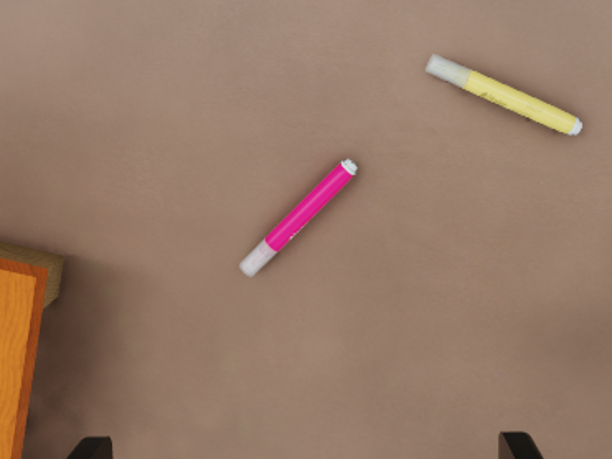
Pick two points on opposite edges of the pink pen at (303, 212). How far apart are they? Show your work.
Real span: about 10.0 cm
Opposite edges: (270, 246), (352, 163)
Span in the image = sqrt((352 - 270)^2 + (246 - 163)^2) = 117 px
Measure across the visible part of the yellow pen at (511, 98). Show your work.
Real span: about 9.9 cm
Opposite edges: (468, 79), (580, 129)
Span in the image = sqrt((580 - 468)^2 + (129 - 79)^2) = 123 px
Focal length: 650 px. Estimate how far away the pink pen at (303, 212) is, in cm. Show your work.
Distance = focal length * real span / span in the image = 650 * 10.0 / 117 = 55.6 cm
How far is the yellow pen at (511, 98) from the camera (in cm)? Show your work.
Distance = focal length * real span / span in the image = 650 * 9.9 / 123 = 52.3 cm
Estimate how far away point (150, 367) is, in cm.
59.9
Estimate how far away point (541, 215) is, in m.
0.552
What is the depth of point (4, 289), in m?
0.486
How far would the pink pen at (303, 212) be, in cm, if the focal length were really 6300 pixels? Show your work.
Distance = focal length * real span / span in the image = 6300 * 10.0 / 117 = 538.5 cm
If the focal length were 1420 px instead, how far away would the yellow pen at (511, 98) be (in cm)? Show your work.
Distance = focal length * real span / span in the image = 1420 * 9.9 / 123 = 114.3 cm
